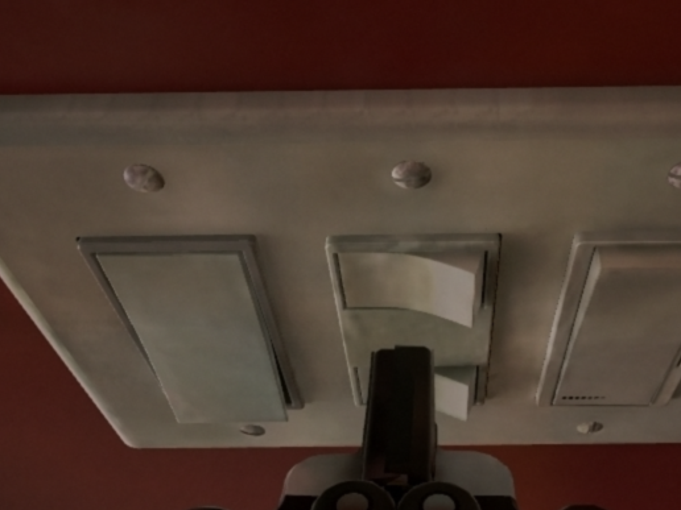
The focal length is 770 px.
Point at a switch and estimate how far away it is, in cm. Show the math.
Location: (454, 295)
Edge pixels: (343, 289), (481, 289)
Apparent span = 481 - 343 = 138 px
True span ~ 2.8 cm
Distance from the camera = focal length * true span / apparent span = 770 * 2.8 / 138 = 15.6 cm
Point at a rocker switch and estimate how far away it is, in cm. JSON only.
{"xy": [192, 318], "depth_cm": 15.9}
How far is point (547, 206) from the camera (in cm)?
13.7
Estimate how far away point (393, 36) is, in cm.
11.7
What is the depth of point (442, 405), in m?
0.187
